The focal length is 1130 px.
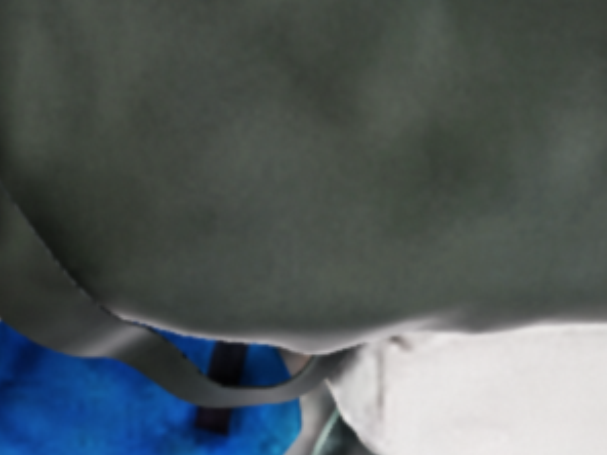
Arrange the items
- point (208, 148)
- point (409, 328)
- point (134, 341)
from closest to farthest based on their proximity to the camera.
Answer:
point (208, 148), point (409, 328), point (134, 341)

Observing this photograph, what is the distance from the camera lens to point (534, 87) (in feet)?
0.843

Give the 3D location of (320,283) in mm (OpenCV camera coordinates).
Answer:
(4, 13, 262)

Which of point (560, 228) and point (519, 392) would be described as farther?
point (519, 392)

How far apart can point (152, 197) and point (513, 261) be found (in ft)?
0.281

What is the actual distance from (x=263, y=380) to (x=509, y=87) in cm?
12.9

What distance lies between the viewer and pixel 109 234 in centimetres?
27.2

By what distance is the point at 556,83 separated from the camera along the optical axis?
25.8 cm

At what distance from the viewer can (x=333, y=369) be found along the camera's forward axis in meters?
0.321

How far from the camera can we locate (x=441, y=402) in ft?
1.063

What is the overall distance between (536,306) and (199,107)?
9.3 cm

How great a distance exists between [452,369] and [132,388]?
9.4 cm

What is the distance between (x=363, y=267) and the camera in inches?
10.31

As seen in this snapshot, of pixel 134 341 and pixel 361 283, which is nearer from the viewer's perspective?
pixel 361 283

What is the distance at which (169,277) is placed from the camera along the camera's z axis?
26.9 cm

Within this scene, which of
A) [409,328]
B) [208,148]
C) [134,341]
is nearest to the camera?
[208,148]

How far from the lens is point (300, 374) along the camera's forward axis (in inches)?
12.12

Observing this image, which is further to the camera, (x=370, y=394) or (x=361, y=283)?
(x=370, y=394)

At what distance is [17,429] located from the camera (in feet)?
1.097

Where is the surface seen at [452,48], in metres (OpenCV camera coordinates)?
(0.034, -0.041, 0.257)

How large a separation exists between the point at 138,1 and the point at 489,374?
0.469 ft

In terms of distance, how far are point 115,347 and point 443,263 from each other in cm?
10.6

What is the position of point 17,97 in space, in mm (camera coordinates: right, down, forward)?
(-69, -31, 271)
